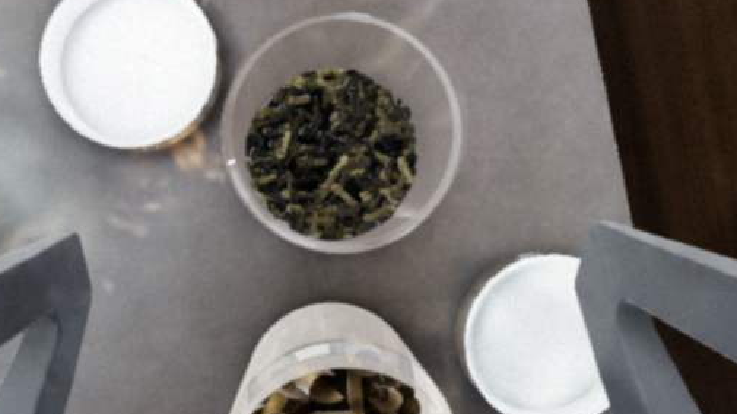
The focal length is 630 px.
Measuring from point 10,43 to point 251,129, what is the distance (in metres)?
0.121

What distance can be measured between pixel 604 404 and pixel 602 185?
100 millimetres

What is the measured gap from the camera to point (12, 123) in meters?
0.281

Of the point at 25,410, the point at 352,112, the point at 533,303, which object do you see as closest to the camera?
the point at 25,410

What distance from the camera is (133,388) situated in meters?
0.285

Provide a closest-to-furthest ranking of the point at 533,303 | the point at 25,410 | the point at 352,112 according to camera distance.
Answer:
the point at 25,410 → the point at 352,112 → the point at 533,303

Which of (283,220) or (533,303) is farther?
(533,303)

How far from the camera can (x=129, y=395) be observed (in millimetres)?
285

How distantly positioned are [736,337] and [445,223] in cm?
22.5

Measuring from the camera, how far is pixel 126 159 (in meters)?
0.287

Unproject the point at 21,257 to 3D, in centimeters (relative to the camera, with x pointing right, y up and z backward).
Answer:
(-5.0, -0.7, -8.6)

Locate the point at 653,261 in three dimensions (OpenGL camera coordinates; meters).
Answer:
(0.039, -0.008, -0.092)

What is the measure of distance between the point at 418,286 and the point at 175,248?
116 millimetres

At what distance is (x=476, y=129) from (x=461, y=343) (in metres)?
0.100

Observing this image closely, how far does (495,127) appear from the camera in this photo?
0.998 ft

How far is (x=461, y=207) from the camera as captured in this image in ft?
0.991

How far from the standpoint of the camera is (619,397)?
101 millimetres

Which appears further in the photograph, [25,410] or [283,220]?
[283,220]

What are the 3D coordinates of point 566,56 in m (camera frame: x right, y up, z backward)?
(0.092, 0.071, -0.308)

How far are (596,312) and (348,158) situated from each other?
0.600 ft

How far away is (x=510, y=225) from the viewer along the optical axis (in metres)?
0.304

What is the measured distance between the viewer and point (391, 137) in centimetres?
28.2
